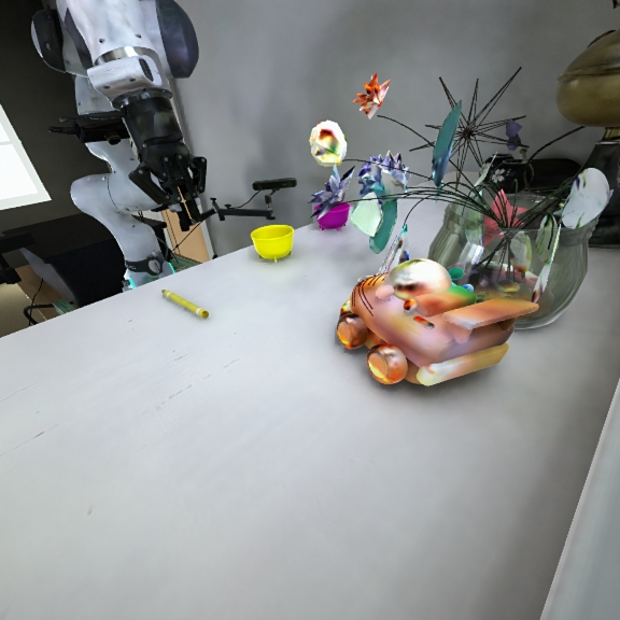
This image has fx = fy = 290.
Could you tell me whether the yellow bowl would fit into a gap 0.1m wide? Reply YES or NO. -> YES
Is it the starburst ornament at [464, 135] or the orange toy vehicle that's closer to the camera? -> The orange toy vehicle is closest.
As seen in the photo, which lies farther from the camera: the colourful paper flowers or the yellow bowl? -> The yellow bowl is farther.
